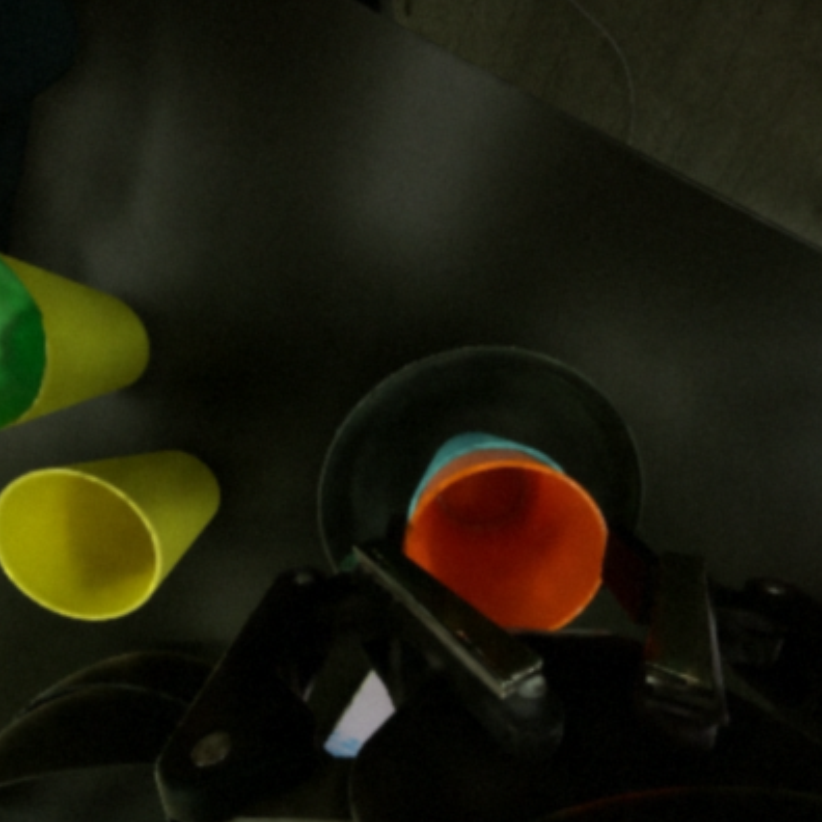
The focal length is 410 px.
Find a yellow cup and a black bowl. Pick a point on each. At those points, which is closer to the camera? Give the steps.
Yellow cup: at (75, 540), depth ≈ 22.4 cm
Black bowl: at (57, 810), depth ≈ 28.1 cm
Compare the depths: 22.4 < 28.1
Answer: yellow cup
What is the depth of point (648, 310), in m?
0.239
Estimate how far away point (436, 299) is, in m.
0.238
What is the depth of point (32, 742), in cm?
20.6
